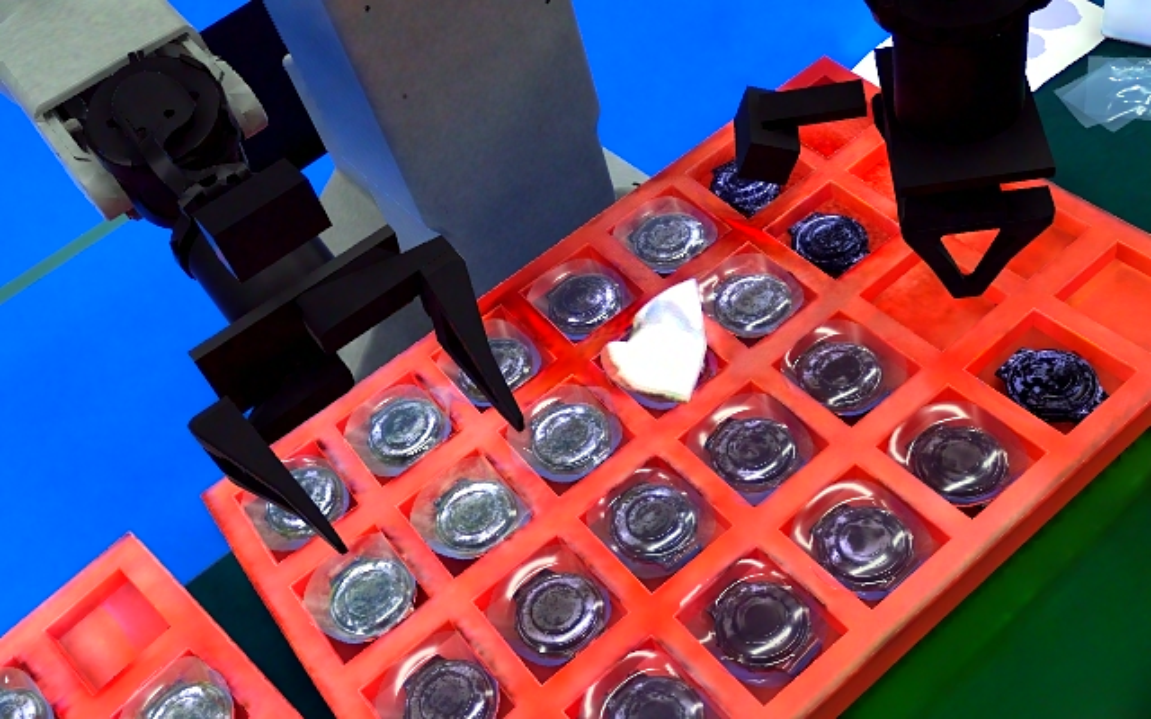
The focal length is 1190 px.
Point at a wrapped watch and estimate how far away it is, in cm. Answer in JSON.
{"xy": [891, 538], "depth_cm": 59.4}
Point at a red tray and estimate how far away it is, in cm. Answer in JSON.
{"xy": [126, 631], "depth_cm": 67.8}
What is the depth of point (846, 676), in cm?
55.3
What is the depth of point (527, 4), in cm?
89.1
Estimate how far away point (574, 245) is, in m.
0.778
